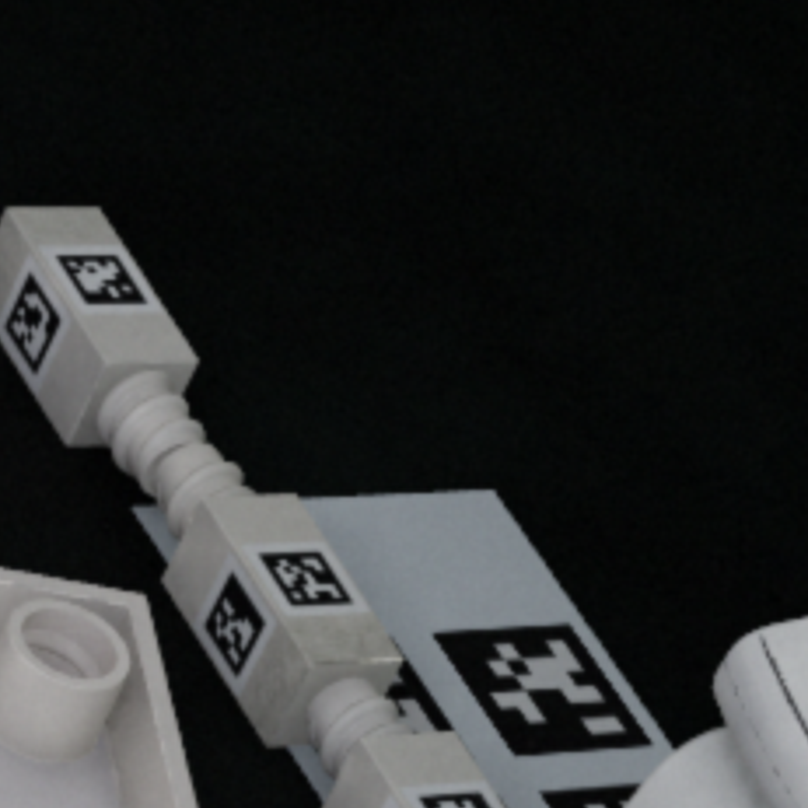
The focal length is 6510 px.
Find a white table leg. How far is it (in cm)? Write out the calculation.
Pixel: (295, 641)
Opposite edges: (192, 629), (328, 542)
Size in pixels = √((328 - 192)² + (629 - 542)²) = 161 px
Actual size ≈ 4.1 cm
Distance from the camera = focal length · actual size / size in pixels = 6510 · 4.1 / 161 = 165.8 cm
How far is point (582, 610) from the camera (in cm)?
175.2
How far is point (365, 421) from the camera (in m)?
1.775
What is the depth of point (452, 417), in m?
1.793
